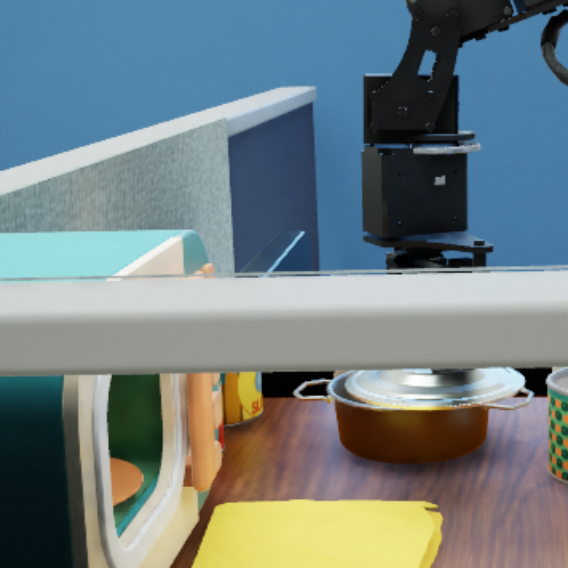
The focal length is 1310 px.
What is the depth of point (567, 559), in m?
0.598
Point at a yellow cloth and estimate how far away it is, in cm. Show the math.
Location: (280, 551)
Edge pixels: (196, 553), (437, 553)
Size in pixels = 437 − 196 = 241 px
Physical size ≈ 11.1 cm
Depth = focal length × physical size ÷ size in pixels = 1310 × 11.1 ÷ 241 = 60.3 cm
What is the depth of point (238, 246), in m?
1.334
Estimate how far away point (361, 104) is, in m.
1.880
